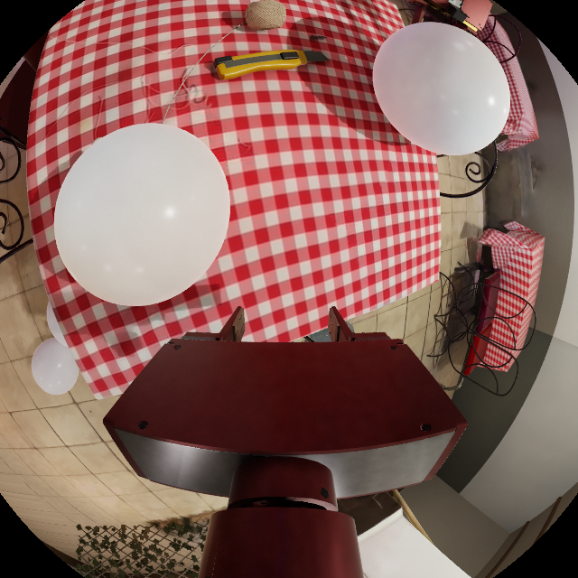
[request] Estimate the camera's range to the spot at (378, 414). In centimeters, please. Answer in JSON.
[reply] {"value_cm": 7.9}
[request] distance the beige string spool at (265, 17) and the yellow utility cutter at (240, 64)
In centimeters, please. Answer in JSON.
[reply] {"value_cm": 8.1}
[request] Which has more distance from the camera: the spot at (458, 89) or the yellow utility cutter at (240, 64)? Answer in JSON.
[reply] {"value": "yellow utility cutter at (240, 64)"}
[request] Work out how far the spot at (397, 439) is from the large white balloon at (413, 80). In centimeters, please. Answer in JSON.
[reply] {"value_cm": 32.8}
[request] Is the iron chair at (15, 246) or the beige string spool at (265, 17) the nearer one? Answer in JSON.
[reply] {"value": "beige string spool"}
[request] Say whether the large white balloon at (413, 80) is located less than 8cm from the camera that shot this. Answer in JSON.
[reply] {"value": false}
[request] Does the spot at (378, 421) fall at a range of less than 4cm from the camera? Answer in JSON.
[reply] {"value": false}
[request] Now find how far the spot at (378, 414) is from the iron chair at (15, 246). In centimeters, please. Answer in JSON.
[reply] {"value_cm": 63.6}
